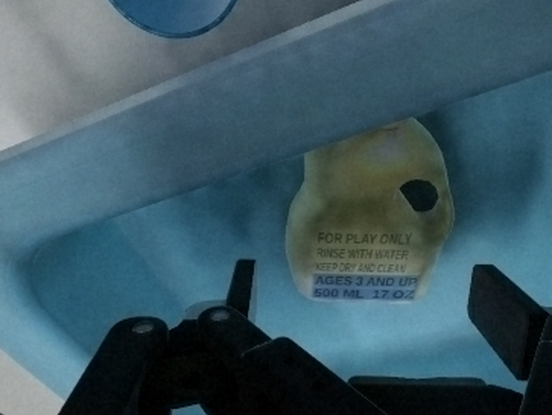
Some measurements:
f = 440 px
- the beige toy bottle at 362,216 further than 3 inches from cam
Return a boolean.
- True
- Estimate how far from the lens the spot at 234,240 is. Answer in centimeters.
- 19 centimeters from the camera.
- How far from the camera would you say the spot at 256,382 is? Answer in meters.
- Roughly 0.09 meters from the viewpoint.
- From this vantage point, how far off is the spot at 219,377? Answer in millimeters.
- 114 millimeters, roughly.
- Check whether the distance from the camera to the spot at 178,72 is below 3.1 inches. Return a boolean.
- False
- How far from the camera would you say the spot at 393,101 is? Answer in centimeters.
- The camera is 8 centimeters from the spot at 393,101.
